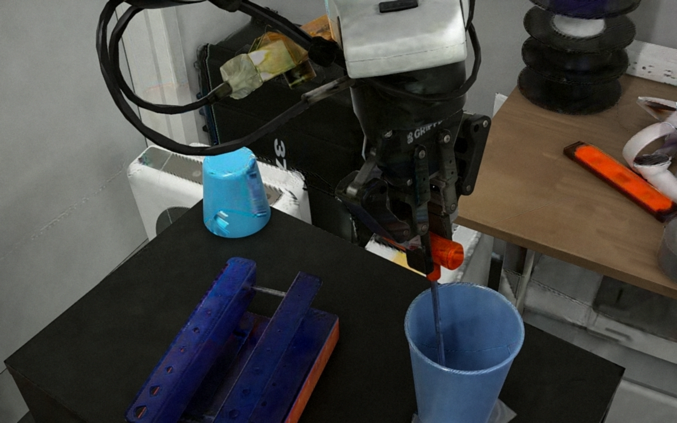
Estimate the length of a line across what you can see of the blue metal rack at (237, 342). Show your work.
Real span ≈ 12.8 cm
Edge pixels: (185, 323), (305, 405)
Apparent span = sqrt((305 - 185)^2 + (405 - 323)^2) = 145 px
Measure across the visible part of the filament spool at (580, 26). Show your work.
Real span ≈ 20.3 cm
Edge pixels: (524, 26), (636, 27)
Apparent span = sqrt((636 - 524)^2 + (27 - 26)^2) = 112 px
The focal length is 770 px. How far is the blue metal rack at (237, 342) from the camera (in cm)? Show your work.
Distance = focal length * real span / apparent span = 770 * 12.8 / 145 = 68.0 cm
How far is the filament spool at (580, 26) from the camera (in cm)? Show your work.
Distance = focal length * real span / apparent span = 770 * 20.3 / 112 = 139.6 cm
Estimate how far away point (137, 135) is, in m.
2.066
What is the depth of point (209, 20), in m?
1.972
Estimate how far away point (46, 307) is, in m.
1.975
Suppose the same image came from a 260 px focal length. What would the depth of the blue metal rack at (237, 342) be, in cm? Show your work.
Distance = focal length * real span / apparent span = 260 * 12.8 / 145 = 23.0 cm
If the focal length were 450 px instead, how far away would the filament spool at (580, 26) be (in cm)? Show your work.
Distance = focal length * real span / apparent span = 450 * 20.3 / 112 = 81.6 cm
